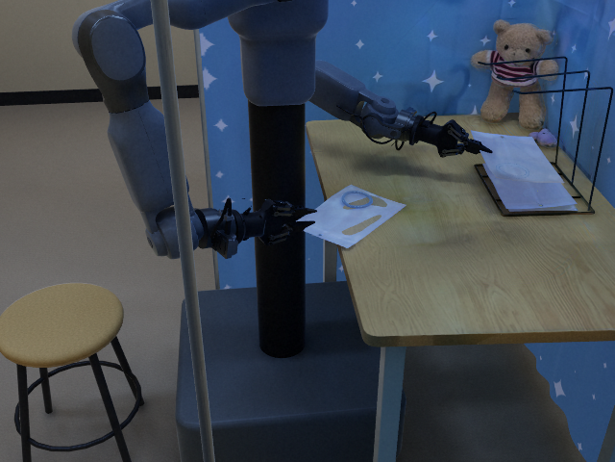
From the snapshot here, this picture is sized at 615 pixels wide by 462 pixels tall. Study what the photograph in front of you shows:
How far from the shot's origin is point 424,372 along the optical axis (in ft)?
7.285

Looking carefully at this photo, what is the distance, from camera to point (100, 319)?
173.8cm

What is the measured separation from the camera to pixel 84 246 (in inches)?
112.31

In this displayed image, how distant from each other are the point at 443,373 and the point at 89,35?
157.4 centimetres

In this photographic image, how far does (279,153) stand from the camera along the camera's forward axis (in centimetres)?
158.9

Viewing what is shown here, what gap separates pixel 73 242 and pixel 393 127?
169.4cm

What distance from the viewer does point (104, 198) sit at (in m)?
3.198

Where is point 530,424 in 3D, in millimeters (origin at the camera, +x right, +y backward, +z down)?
(648, -2035, 561)

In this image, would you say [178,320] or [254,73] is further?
[178,320]

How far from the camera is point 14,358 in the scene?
1632 millimetres

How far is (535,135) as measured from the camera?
1929 millimetres

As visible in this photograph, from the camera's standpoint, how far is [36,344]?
1.658 metres

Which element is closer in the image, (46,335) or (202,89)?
(46,335)

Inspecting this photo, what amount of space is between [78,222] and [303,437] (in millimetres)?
1681

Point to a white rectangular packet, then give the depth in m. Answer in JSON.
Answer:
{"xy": [361, 216], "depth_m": 1.585}

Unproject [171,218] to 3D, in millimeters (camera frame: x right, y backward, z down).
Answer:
(-242, -1249, -23)

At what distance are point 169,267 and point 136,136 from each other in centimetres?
161.6

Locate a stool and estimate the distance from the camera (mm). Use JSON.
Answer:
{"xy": [69, 312], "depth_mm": 1761}

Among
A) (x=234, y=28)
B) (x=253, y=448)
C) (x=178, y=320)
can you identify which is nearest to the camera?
(x=234, y=28)
